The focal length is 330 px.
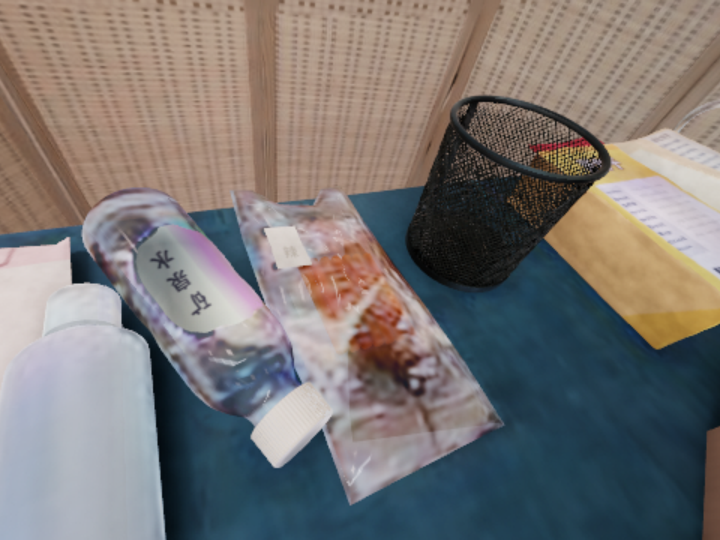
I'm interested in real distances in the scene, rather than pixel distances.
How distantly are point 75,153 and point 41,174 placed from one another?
0.297 ft

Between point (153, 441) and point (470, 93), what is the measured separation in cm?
100.3

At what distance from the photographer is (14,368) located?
0.12 m

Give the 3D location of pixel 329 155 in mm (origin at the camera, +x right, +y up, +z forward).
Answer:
(-96, 332, 934)

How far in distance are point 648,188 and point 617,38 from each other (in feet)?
2.36

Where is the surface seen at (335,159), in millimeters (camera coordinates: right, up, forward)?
(-81, 324, 951)

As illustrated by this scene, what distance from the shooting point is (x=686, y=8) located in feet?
2.27

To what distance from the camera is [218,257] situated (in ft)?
0.53

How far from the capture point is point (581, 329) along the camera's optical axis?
0.24 m

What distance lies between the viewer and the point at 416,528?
0.14 meters

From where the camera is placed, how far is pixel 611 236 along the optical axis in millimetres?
249

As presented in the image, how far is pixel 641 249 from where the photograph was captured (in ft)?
0.77

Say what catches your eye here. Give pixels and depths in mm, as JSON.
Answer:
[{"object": "black mesh container", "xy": [426, 212], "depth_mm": 221}, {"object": "yellow snack bag", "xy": [671, 231], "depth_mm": 238}, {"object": "clear bottle", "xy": [251, 378], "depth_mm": 129}, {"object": "clear bag", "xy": [332, 291], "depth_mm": 186}]

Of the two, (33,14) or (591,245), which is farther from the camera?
(33,14)

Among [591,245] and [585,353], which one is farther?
[591,245]

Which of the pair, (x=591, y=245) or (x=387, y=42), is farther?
(x=387, y=42)

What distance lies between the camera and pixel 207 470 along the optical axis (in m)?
0.14

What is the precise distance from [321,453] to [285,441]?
4.1 centimetres
